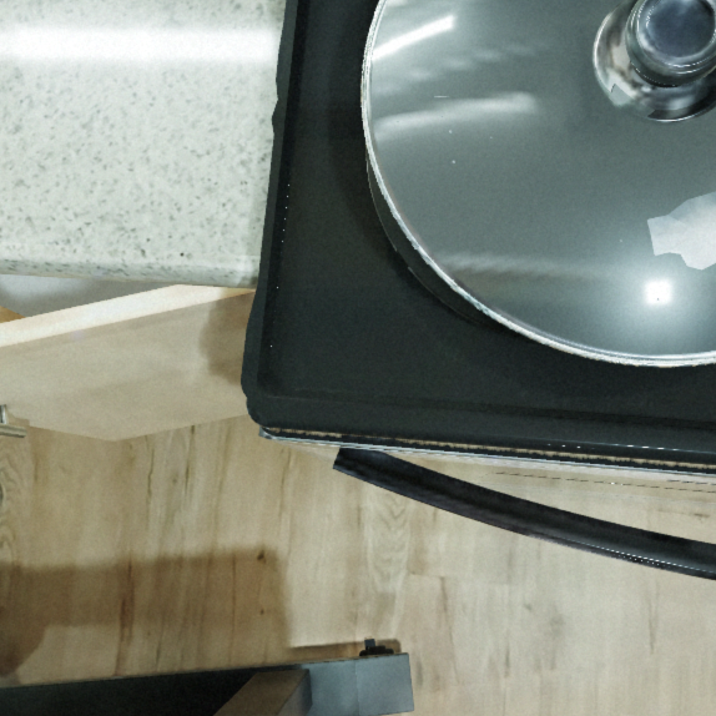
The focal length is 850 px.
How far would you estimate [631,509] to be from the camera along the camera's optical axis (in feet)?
4.284

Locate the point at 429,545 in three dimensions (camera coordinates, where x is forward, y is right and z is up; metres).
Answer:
(1.322, 0.111, -0.292)

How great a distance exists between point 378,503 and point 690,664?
0.514 meters

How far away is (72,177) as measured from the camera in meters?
0.550

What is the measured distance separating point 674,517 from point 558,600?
0.217m

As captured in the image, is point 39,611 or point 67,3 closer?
point 67,3

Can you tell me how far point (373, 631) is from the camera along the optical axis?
1.308 metres

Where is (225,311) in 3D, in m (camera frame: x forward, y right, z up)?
(0.681, -0.107, 0.038)

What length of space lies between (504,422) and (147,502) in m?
1.043

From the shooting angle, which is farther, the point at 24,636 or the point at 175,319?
the point at 24,636

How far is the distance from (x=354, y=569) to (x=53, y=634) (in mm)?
495

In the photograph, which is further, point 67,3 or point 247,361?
point 67,3

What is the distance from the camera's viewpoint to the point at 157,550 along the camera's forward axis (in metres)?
1.356

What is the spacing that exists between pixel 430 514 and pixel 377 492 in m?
0.091

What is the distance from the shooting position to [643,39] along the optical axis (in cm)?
34.6

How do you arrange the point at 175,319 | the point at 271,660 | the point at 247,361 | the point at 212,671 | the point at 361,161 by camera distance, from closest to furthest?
the point at 247,361 < the point at 361,161 < the point at 175,319 < the point at 212,671 < the point at 271,660

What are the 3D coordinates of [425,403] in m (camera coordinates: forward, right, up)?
(0.447, 0.036, -0.024)

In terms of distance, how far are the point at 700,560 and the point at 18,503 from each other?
117.6 cm

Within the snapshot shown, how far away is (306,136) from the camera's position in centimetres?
48.6

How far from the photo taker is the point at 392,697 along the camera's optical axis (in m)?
1.202

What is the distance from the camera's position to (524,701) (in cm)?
127.4

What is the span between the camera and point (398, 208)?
389 millimetres

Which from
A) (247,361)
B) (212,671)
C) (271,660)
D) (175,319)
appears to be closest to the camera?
(247,361)
